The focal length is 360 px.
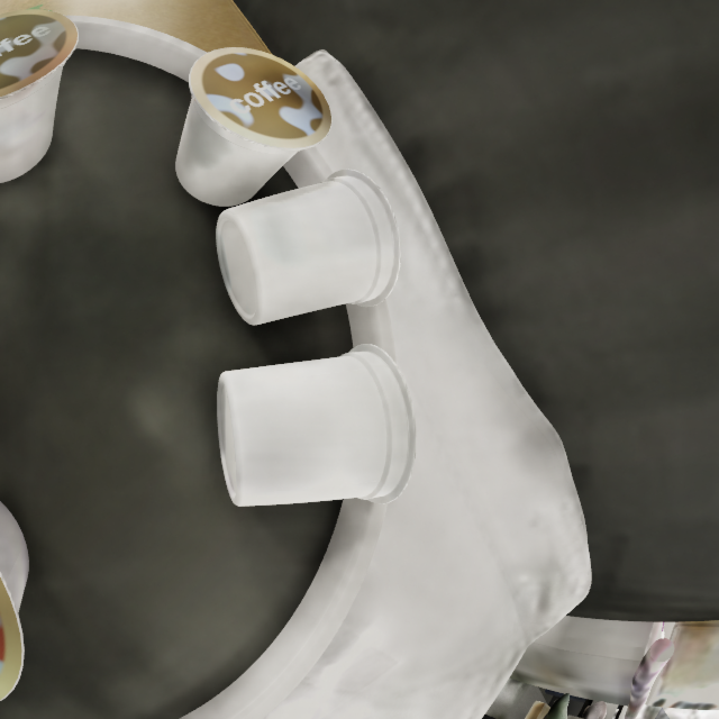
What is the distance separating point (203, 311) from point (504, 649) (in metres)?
0.659

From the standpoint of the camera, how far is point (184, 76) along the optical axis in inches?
4.62

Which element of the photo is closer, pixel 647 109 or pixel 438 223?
pixel 647 109

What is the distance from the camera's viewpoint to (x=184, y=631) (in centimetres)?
8.3

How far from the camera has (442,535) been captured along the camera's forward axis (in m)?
0.392

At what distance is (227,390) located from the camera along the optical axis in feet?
0.273

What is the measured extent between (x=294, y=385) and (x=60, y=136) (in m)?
0.130

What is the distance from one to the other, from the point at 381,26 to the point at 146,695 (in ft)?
1.922

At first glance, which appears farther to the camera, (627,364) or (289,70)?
(627,364)

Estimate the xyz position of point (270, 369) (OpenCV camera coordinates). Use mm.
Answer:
(-23, 3, 94)

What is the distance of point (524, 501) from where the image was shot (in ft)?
1.310

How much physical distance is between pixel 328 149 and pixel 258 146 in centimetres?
31.1

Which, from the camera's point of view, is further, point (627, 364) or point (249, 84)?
point (627, 364)

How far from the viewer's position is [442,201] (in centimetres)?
39.8

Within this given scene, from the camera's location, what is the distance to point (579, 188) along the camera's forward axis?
284mm

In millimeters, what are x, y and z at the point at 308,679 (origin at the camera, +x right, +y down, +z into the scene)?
(-49, 309, 253)

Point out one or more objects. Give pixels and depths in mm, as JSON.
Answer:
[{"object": "small cup", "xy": [280, 115], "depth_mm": 92}]

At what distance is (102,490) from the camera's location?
8.1 centimetres
